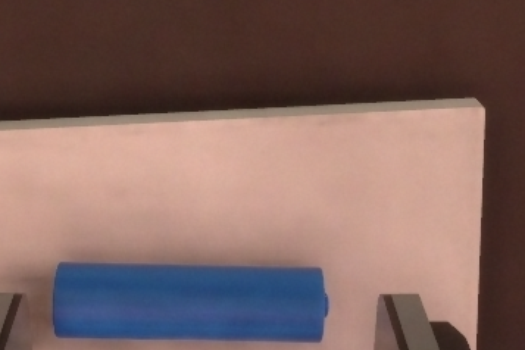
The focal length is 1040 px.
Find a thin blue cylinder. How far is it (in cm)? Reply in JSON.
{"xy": [225, 303], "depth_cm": 18.7}
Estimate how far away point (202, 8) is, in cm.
19.5
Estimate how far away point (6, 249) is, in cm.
19.8
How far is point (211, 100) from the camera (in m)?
0.202
